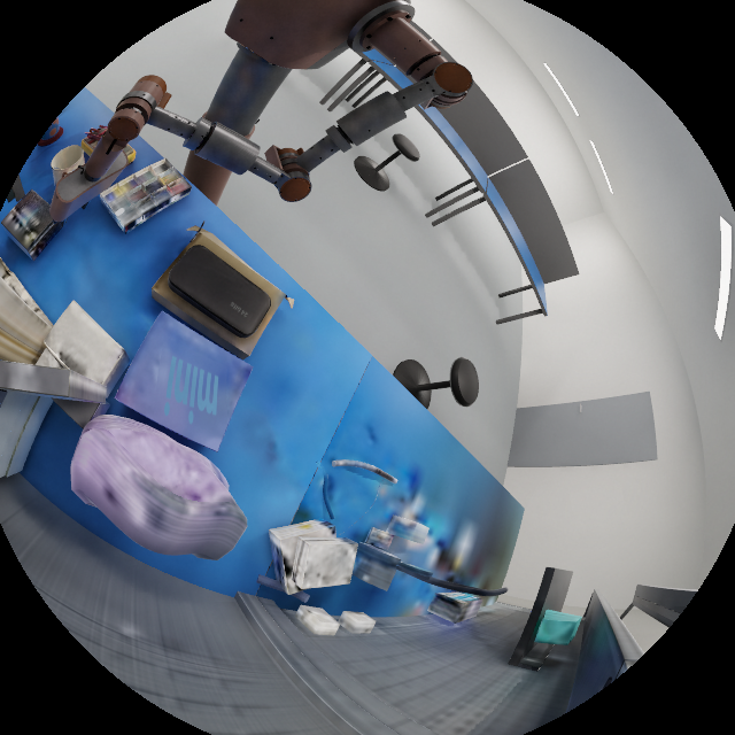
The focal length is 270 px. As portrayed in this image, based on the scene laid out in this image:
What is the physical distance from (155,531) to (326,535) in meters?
0.418

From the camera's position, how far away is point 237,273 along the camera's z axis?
481mm

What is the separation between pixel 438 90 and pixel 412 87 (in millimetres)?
48

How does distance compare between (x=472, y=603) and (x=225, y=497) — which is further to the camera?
(x=472, y=603)

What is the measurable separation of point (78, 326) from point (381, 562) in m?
0.791

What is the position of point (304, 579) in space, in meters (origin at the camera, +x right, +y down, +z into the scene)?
(-0.127, 0.429, 0.431)

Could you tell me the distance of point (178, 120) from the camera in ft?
0.644

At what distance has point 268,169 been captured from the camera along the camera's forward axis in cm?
35.0

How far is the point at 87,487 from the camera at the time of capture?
16.4cm

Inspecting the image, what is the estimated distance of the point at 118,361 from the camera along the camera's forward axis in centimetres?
31.0

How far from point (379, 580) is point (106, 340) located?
0.749 meters

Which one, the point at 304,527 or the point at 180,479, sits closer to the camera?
the point at 180,479

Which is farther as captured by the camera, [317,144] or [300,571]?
[300,571]

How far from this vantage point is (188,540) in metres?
0.222

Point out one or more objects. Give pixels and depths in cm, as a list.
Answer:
- purple bag [172,505]: 21.7 cm
- black zipped tool case [221,286]: 45.6 cm
- blue box [170,364]: 36.2 cm
- clear parts box [147,192]: 38.1 cm
- brown cardboard box [200,322]: 44.7 cm
- small white box [77,346]: 25.7 cm

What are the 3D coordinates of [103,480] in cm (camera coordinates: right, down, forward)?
(-27.7, 11.9, 17.5)

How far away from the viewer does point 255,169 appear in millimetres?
337

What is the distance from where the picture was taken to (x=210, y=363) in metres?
0.409
